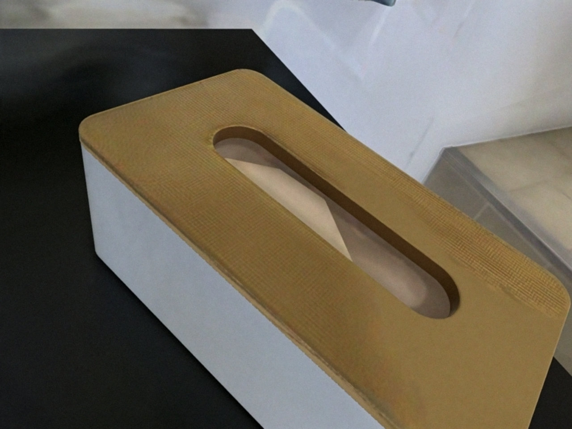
Prompt: How far off is the white tissue box at 269,361 from whoever took this picture (metres)?
Response: 0.174

Prompt: depth of the point at 247,195
Report lengths in metres.
Response: 0.192

Prompt: Would you say the point at 235,103 sits under 0.2 m away from the camera? True or false?
Response: false

Prompt: Where along the depth axis is the point at 533,275, counting from the camera (metres)?
Response: 0.204

Prompt: In this picture, how far from the camera is the point at 210,161 (metres)?
Response: 0.201

Prompt: Tell me how far into the scene the point at 377,237 sits, measured from the camera. Report lengths in metres.
Response: 0.230

Prompt: is the point at 405,275 closer than 0.1 m to the camera
True or false?
Response: false

Prompt: What depth would a depth sensor at the camera report for the point at 259,317 (metres)?
Response: 0.162

